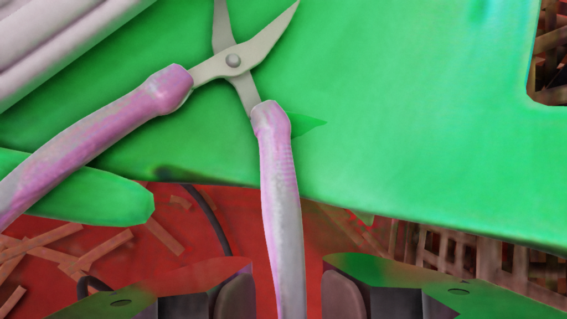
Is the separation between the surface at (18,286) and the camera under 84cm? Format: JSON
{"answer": true}
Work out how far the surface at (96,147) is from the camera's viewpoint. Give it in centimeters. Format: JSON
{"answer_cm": 12.4}
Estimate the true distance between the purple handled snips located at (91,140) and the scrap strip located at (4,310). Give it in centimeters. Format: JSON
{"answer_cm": 35.1}
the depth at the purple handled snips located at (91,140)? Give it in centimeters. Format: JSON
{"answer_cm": 12.2}
